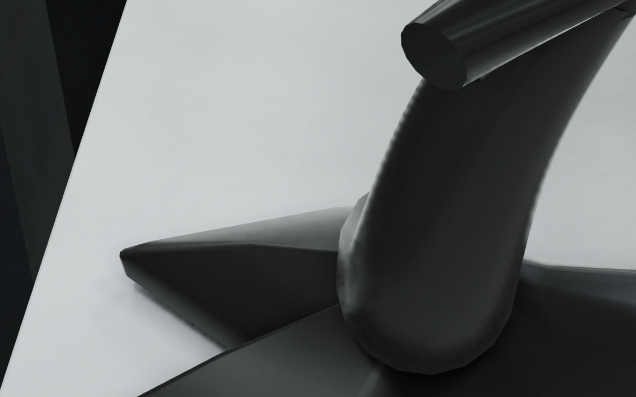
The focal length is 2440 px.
> I want to know how far the surface at x=602, y=60 is from the camera.
470 mm.
> The surface at x=629, y=106 — depth?
656 mm.
> is the surface at x=64, y=32 more distant from the lens than the surface at x=534, y=27
Return a boolean.
True
